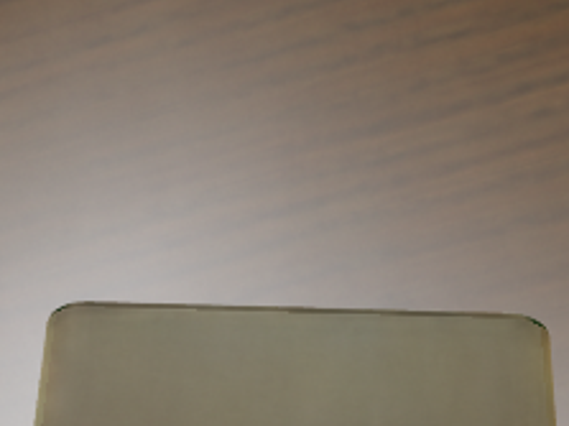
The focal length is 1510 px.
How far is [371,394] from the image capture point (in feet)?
0.280

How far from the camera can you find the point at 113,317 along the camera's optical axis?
0.088m

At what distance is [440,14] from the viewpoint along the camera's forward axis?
0.171 m

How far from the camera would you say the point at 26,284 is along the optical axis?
0.615ft

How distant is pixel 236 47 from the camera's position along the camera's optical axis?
175 millimetres

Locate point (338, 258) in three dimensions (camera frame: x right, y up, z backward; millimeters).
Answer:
(6, -5, -181)

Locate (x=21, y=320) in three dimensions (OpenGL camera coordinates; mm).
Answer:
(-33, -13, -189)

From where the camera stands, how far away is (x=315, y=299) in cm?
18.2

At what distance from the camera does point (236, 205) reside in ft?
0.593

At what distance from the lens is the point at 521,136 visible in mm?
173

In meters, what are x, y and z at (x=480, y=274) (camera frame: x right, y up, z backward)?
(0.023, -0.007, -0.179)

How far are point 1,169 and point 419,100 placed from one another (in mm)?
52

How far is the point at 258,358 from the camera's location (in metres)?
0.087
